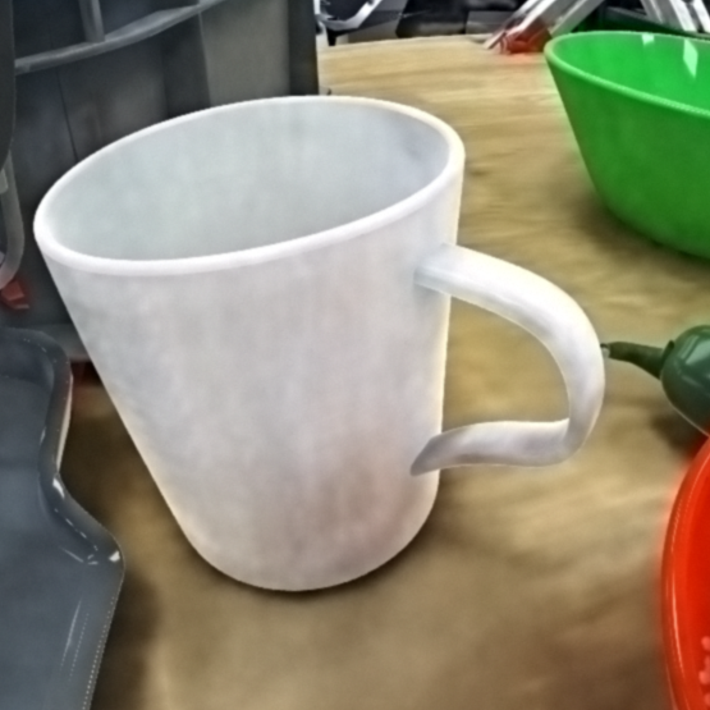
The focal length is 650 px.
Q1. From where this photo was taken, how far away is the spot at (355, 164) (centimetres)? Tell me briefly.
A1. It's 13.3 cm away.

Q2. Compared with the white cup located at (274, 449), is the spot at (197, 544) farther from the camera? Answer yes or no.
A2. Yes.

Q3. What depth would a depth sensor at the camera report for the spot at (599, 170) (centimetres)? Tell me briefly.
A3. Looks like 22.8 cm.

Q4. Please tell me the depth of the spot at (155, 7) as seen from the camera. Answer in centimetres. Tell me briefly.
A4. About 17.3 cm.

